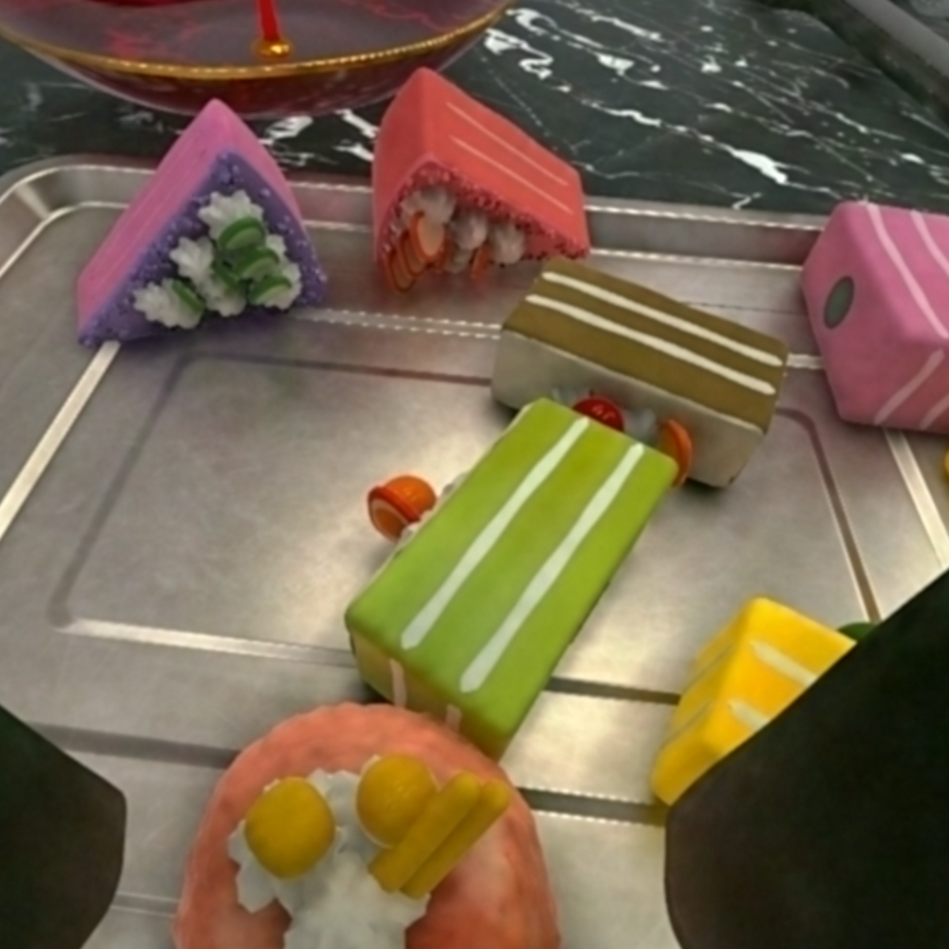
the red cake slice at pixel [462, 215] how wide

2 in

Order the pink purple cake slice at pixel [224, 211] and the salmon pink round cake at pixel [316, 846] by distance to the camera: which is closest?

The salmon pink round cake

